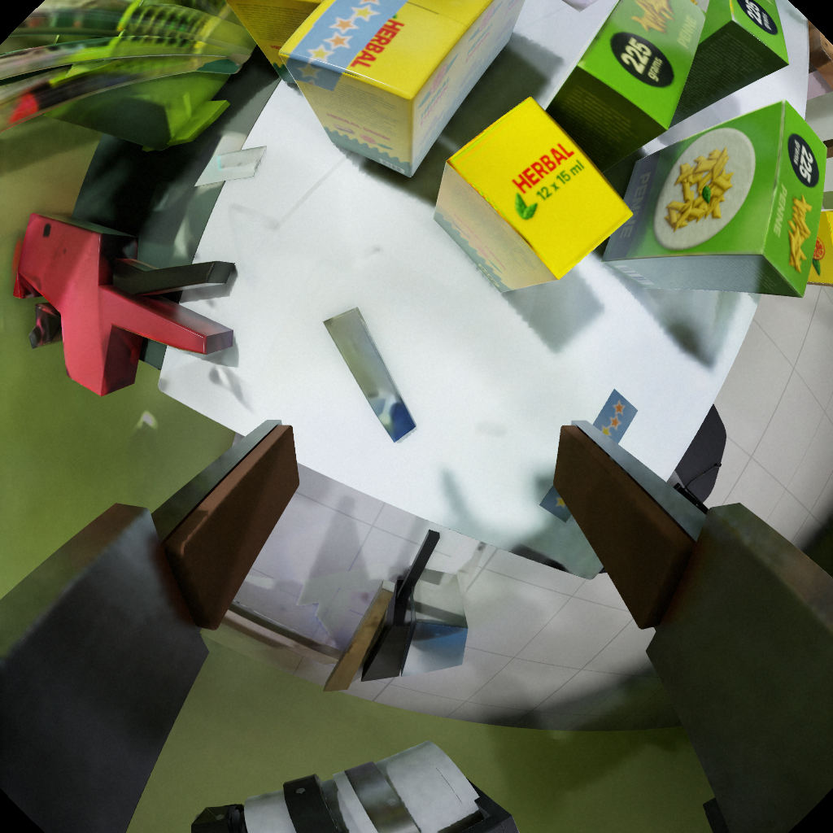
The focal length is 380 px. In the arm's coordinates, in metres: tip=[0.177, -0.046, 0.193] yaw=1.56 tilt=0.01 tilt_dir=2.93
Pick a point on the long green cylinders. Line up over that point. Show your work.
Long green cylinders: pixel (163, 68)
Spot straight below the gripper: (423, 347)
Error right in the image ≈ -0.156 m
Error up in the image ≈ 0.197 m
Image right, in the arm's axes = (cos(yaw), sin(yaw)) = (cos(1.56), sin(1.56)) = (0.011, 1.000)
Image up, in the arm's axes = (-sin(yaw), cos(yaw)) = (-1.000, 0.011)
Move = error right * image right + error up * image up = -0.156 * (0.011, 1.000) + 0.197 * (-1.000, 0.011) = (-0.199, -0.154) m
Goal = tip + move = (0.177, -0.046) + (-0.199, -0.154) = (-0.022, -0.200) m
Distance to move = sqrt((-0.199)^2 + (-0.154)^2) = 0.252 m
Lined up before the move (within 0.02 m)? 0.252 >= 0.02, so no
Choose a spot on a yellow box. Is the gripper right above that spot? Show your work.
Yellow box: pixel (544, 198)
Spot straight below the gripper: (423, 347)
Error right in the image ≈ 0.046 m
Error up in the image ≈ 0.075 m
Image right, in the arm's axes = (cos(yaw), sin(yaw)) = (cos(1.56), sin(1.56)) = (0.011, 1.000)
Image up, in the arm's axes = (-sin(yaw), cos(yaw)) = (-1.000, 0.011)
Move = error right * image right + error up * image up = 0.046 * (0.011, 1.000) + 0.075 * (-1.000, 0.011) = (-0.074, 0.047) m
Goal = tip + move = (0.177, -0.046) + (-0.074, 0.047) = (0.103, 0.001) m
Distance to move = sqrt((-0.074)^2 + 0.047^2) = 0.088 m
Lined up (within 0.02 m)? 0.088 >= 0.02, so no
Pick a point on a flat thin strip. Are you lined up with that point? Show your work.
Flat thin strip: pixel (366, 372)
Spot straight below the gripper: (423, 347)
Error right in the image ≈ -0.038 m
Error up in the image ≈ -0.015 m
Image right, in the arm's axes = (cos(yaw), sin(yaw)) = (cos(1.56), sin(1.56)) = (0.011, 1.000)
Image up, in the arm's axes = (-sin(yaw), cos(yaw)) = (-1.000, 0.011)
Move = error right * image right + error up * image up = -0.038 * (0.011, 1.000) + (-0.015) * (-1.000, 0.011) = (0.015, -0.038) m
Goal = tip + move = (0.177, -0.046) + (0.015, -0.038) = (0.192, -0.084) m
Distance to move = sqrt(0.015^2 + (-0.038)^2) = 0.041 m
Lined up (within 0.02 m)? 0.041 >= 0.02, so no
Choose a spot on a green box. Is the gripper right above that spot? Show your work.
Green box: pixel (768, 200)
Spot straight below the gripper: (423, 347)
Error right in the image ≈ 0.141 m
Error up in the image ≈ 0.090 m
Image right, in the arm's axes = (cos(yaw), sin(yaw)) = (cos(1.56), sin(1.56)) = (0.011, 1.000)
Image up, in the arm's axes = (-sin(yaw), cos(yaw)) = (-1.000, 0.011)
Move = error right * image right + error up * image up = 0.141 * (0.011, 1.000) + 0.090 * (-1.000, 0.011) = (-0.088, 0.142) m
Goal = tip + move = (0.177, -0.046) + (-0.088, 0.142) = (0.089, 0.096) m
Distance to move = sqrt((-0.088)^2 + 0.142^2) = 0.167 m
Lined up (within 0.02 m)? 0.167 >= 0.02, so no
